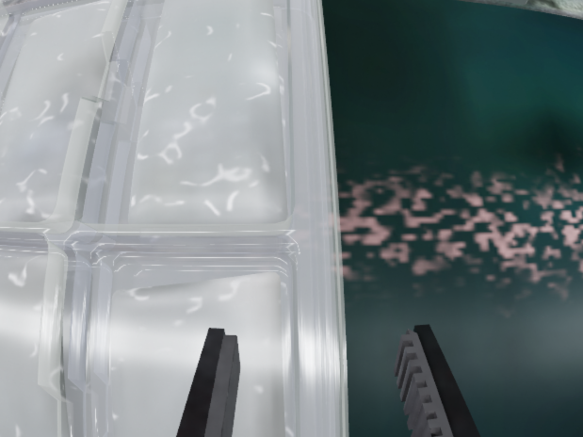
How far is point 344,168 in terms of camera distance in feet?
0.624

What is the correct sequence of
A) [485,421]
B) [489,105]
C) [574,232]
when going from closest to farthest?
[485,421]
[574,232]
[489,105]

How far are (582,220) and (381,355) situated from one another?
0.419ft

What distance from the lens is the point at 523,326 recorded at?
0.541ft

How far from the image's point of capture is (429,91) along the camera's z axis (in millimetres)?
204

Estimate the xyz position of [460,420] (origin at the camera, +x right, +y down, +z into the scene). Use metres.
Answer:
(0.030, 0.038, 0.065)

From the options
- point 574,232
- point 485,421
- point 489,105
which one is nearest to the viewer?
point 485,421

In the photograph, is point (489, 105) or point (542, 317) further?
point (489, 105)

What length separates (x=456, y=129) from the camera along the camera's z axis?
0.644 feet

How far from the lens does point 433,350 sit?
0.082 meters

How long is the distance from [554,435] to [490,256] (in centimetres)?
9.5

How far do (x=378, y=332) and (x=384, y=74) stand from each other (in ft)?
0.434

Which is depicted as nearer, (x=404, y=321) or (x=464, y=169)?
(x=404, y=321)

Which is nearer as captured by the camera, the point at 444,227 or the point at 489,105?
the point at 444,227

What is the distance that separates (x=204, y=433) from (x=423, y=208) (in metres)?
0.147

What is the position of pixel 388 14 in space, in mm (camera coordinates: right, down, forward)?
(59, -122, 222)

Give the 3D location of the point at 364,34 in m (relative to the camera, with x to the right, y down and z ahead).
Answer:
(0.042, -0.105, 0.217)

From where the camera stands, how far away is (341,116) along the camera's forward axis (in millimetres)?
199

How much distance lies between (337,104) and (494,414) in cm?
16.7

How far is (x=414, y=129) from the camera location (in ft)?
0.645

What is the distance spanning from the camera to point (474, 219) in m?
0.181

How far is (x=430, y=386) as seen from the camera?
74 mm

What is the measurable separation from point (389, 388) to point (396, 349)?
17 millimetres
